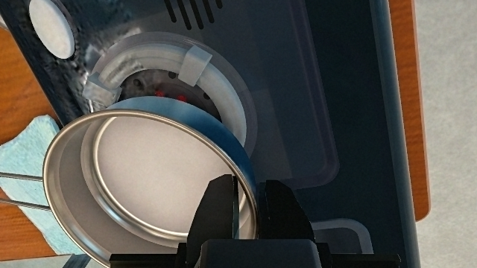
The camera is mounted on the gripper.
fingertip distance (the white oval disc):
12.5 cm
